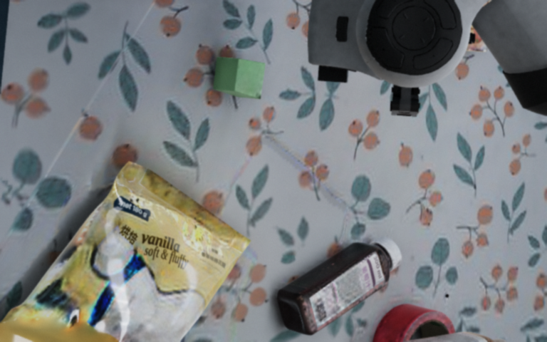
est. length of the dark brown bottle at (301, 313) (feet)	0.5
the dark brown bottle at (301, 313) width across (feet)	0.2
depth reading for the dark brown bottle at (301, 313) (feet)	4.5
